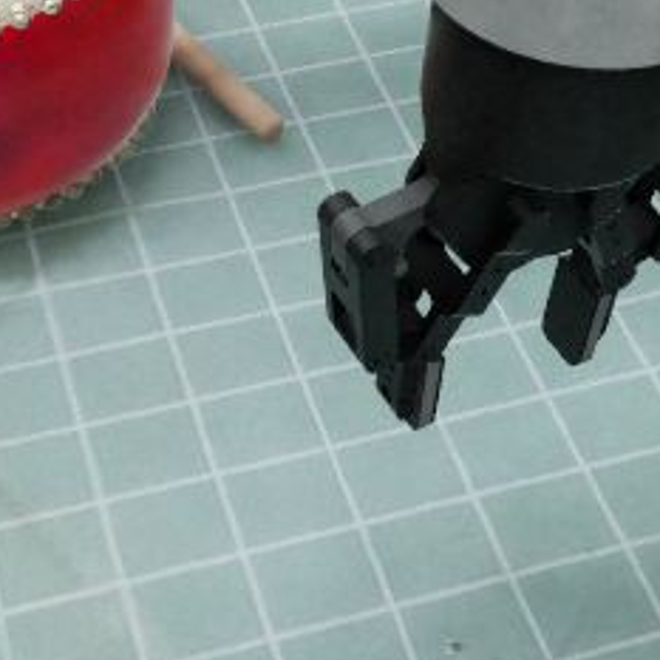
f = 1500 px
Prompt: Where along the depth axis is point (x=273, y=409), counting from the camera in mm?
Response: It's roughly 635 mm from the lens.

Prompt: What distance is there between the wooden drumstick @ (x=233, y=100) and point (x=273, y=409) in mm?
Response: Looks like 187 mm.

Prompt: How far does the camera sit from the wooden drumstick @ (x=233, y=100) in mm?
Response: Approximately 747 mm.

